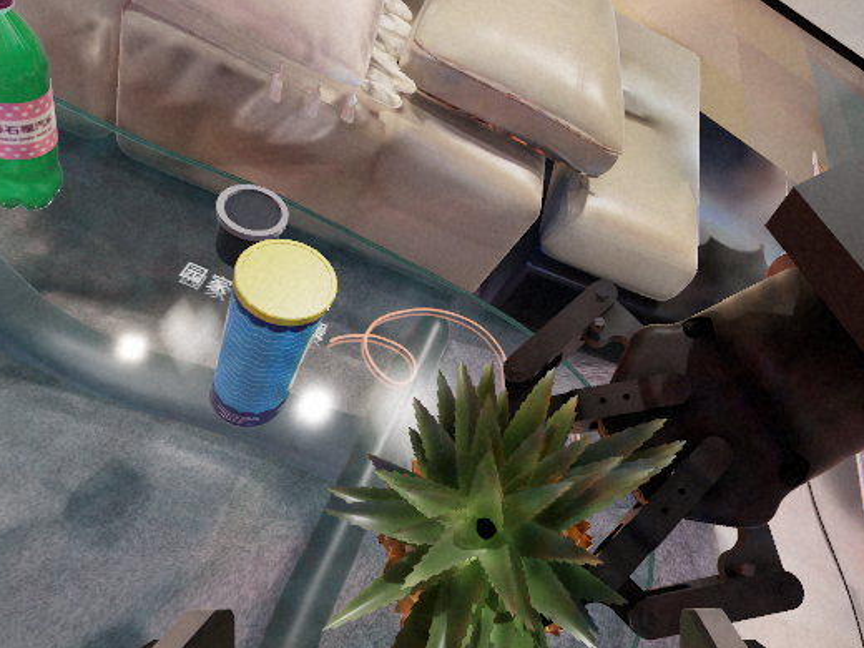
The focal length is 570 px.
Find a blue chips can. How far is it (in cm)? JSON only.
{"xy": [251, 376], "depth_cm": 45.9}
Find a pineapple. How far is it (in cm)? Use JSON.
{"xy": [509, 529], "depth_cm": 16.6}
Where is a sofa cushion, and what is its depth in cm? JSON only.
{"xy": [504, 44], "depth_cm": 90.1}
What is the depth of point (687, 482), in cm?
20.4
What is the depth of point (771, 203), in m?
1.594
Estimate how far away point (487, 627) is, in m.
0.156
